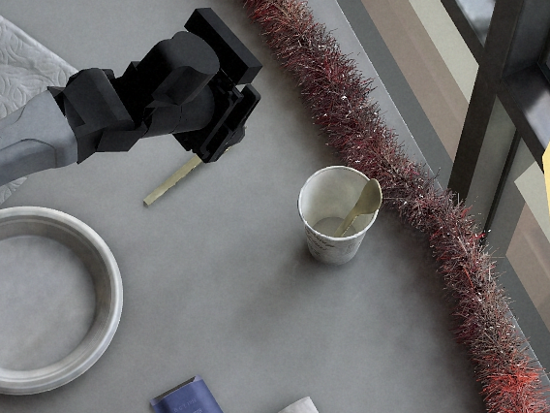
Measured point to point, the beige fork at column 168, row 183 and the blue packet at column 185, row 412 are 0.28 metres apart.
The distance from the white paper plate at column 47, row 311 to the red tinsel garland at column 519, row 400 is 0.53 metres.
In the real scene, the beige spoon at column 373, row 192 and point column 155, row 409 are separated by 0.34 metres, point to point.
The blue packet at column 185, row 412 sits 1.85 metres from the camera.
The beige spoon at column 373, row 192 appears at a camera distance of 1.84 metres.
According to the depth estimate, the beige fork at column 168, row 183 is 1.96 metres from the camera.
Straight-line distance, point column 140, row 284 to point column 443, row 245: 0.35 metres.
